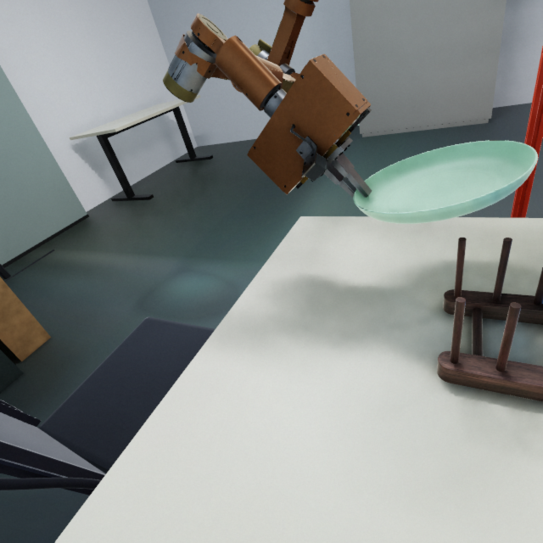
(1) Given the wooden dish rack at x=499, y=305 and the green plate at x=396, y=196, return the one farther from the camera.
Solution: The green plate
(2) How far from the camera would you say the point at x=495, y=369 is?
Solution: Around 308 millimetres
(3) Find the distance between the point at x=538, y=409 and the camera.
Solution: Around 291 millimetres
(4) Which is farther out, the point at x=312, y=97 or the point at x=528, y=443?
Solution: The point at x=312, y=97
